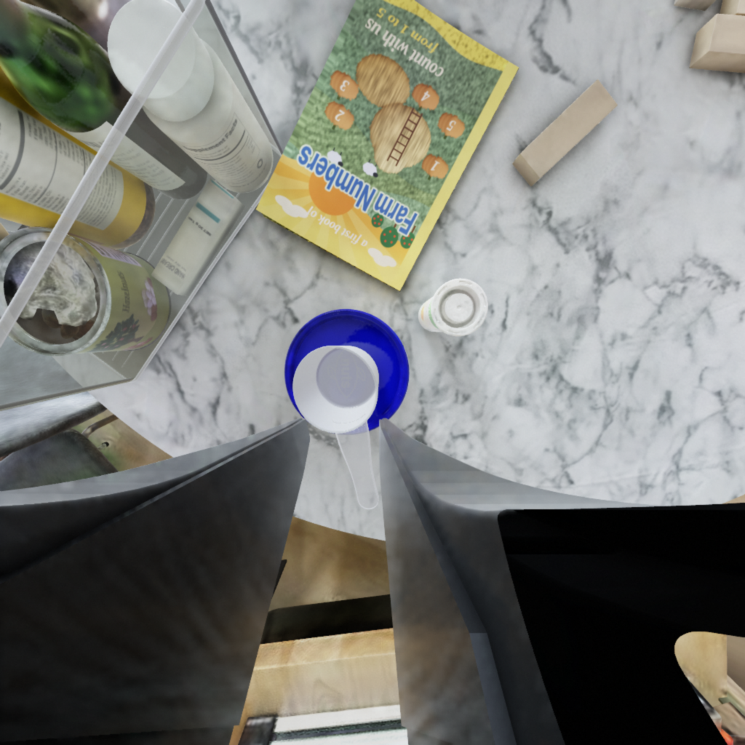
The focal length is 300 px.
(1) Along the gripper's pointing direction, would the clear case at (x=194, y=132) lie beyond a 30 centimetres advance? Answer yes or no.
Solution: no
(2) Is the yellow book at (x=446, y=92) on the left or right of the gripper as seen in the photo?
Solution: right
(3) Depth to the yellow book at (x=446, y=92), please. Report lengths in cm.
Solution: 23 centimetres
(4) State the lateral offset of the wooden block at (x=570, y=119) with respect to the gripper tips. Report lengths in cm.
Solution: right 16 centimetres
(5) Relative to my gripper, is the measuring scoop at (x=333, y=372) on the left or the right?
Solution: left
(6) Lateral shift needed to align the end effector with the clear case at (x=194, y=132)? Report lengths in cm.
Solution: left 9 centimetres
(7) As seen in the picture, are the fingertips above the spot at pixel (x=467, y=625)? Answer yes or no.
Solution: yes
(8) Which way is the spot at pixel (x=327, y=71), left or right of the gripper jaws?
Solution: left
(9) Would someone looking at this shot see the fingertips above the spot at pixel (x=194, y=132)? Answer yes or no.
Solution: no
